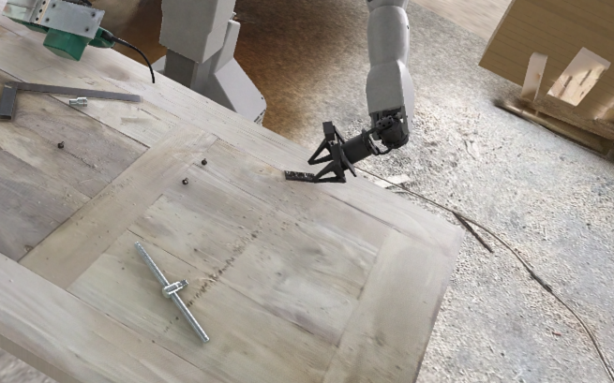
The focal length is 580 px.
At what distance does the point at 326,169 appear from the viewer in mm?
1376

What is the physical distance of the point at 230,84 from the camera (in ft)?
7.32

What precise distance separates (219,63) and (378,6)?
89.8 centimetres

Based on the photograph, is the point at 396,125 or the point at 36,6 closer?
the point at 396,125

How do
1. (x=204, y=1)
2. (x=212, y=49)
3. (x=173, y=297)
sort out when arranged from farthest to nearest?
(x=212, y=49)
(x=204, y=1)
(x=173, y=297)

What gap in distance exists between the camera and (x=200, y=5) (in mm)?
1779

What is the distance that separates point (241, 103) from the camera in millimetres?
2241

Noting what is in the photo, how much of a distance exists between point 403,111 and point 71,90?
803 millimetres

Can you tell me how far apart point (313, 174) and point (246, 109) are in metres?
0.89

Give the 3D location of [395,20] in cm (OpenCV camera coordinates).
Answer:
(21.3, -41.5, 141.1)

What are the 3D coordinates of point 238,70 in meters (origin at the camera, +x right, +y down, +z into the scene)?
(-0.270, -0.478, 2.297)

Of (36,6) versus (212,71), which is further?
(212,71)

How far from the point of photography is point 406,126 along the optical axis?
1342mm

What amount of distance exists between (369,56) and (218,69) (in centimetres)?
92.9

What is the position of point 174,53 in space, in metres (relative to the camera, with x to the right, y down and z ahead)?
(-0.442, -0.461, 1.941)

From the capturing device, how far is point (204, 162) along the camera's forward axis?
4.477 feet

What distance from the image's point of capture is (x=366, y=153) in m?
1.38

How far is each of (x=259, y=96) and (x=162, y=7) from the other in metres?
0.60

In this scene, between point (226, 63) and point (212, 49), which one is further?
point (226, 63)

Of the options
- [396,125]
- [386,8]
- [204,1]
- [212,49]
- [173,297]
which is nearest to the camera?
[173,297]

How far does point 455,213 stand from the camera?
2.78m

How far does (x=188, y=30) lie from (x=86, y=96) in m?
0.54

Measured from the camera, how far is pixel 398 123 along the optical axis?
1339 millimetres
